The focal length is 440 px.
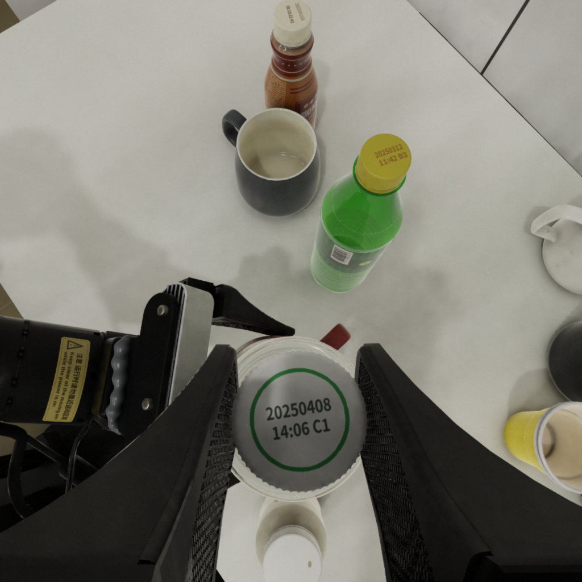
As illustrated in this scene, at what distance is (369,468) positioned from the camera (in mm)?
103

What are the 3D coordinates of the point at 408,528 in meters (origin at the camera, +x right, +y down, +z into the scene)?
(0.019, 0.039, 0.073)

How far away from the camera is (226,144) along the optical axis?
0.524m

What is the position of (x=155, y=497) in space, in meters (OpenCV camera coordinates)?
(-0.019, 0.028, 0.061)

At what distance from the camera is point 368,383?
3.98 inches

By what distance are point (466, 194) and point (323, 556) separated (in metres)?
0.403

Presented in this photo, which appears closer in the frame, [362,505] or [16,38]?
[362,505]

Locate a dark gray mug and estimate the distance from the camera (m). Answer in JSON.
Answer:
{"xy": [282, 169], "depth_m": 0.512}

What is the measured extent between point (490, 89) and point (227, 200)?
352 millimetres

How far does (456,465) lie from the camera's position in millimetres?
69

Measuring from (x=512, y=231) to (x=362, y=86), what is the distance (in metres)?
0.250

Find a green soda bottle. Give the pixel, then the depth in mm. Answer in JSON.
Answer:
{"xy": [360, 212], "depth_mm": 294}

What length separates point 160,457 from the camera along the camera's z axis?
7.0 centimetres

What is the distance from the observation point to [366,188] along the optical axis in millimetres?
268

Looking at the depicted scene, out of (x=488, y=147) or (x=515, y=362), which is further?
(x=488, y=147)

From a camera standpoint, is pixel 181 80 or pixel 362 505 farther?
pixel 181 80

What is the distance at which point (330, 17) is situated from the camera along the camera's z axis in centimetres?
56.5

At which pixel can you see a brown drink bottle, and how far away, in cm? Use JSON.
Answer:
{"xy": [292, 75], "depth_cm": 41.3}

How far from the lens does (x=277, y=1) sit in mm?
570
